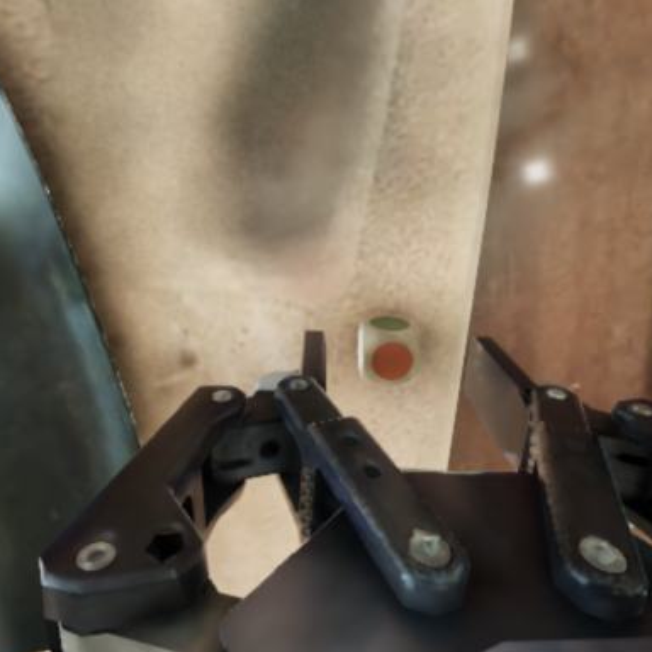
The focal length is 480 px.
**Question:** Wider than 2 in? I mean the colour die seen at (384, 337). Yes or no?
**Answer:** No.

